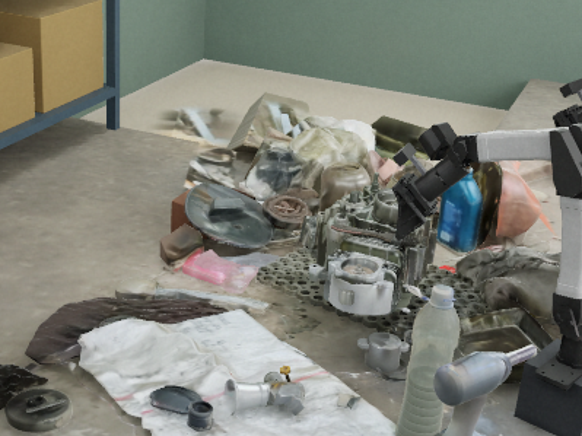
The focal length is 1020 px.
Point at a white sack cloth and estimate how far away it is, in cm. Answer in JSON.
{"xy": [318, 429], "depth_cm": 193.7}
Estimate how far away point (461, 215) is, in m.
2.720
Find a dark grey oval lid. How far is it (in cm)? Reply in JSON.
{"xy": [181, 400], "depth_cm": 196.5}
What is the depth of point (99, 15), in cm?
329.5
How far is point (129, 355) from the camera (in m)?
2.142
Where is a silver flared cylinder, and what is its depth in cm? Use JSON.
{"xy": [258, 398], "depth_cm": 197.0}
